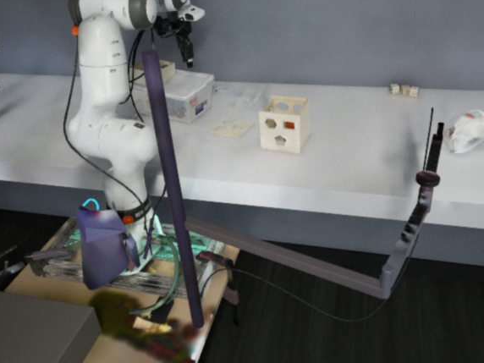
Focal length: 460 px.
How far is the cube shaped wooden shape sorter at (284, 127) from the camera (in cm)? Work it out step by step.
Physical span ~ 20.0 cm
Edge pixels: (284, 95), (284, 151)
Apparent span = 151 - 95 = 56 px
Distance from the camera = focal length * physical span / apparent span = 460 * 20.0 / 56 = 164.3 cm
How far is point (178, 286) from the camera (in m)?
1.186
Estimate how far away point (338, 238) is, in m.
2.445
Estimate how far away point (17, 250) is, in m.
2.790
